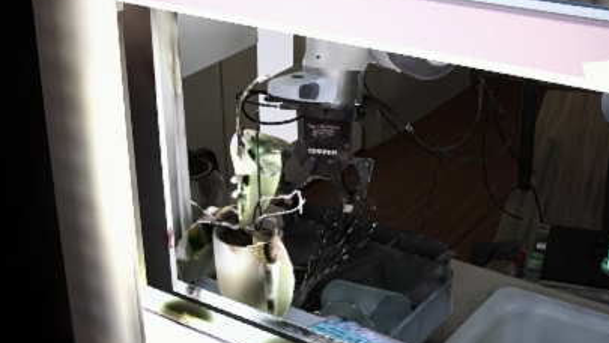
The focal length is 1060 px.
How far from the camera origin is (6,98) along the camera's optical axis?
1197 millimetres

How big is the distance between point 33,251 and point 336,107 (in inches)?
17.61

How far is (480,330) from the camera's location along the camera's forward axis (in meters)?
1.691

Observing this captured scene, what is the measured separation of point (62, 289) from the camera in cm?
126.3

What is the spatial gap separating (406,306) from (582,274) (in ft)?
1.882

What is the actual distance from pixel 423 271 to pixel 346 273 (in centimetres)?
15.3

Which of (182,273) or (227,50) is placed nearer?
(182,273)

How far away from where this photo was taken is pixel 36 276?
4.214 ft

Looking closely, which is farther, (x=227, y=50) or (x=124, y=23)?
(x=227, y=50)

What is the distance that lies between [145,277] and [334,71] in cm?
38.7

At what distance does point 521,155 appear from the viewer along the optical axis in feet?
7.944

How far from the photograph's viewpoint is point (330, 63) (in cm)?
141.5

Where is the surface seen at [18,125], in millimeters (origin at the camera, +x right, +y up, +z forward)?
(-329, 53, 1201)

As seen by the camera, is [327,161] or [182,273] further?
[327,161]

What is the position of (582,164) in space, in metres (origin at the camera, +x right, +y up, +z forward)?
(0.665, 0.017, 2.571)

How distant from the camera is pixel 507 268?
2059 millimetres

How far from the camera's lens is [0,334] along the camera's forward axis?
54.30 inches
